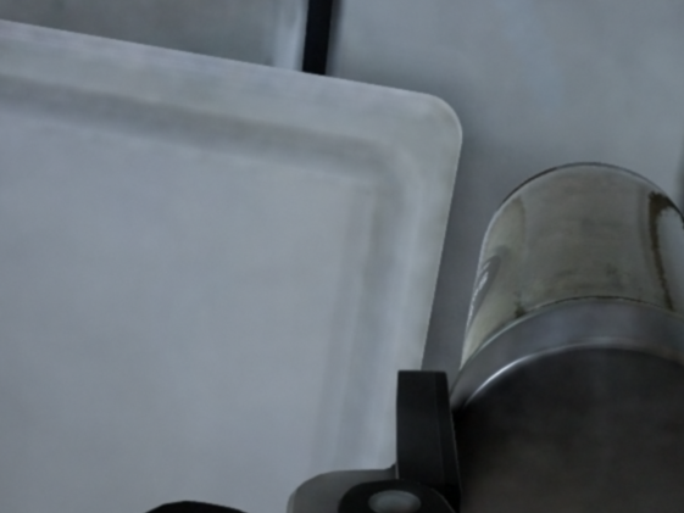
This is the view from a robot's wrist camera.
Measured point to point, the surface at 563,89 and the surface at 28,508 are 18 centimeters apart.
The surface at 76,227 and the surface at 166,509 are 18 centimeters apart.
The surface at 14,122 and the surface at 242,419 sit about 9 centimeters from each other.
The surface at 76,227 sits 28 centimeters from the camera.
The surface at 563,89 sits 29 centimeters from the camera.
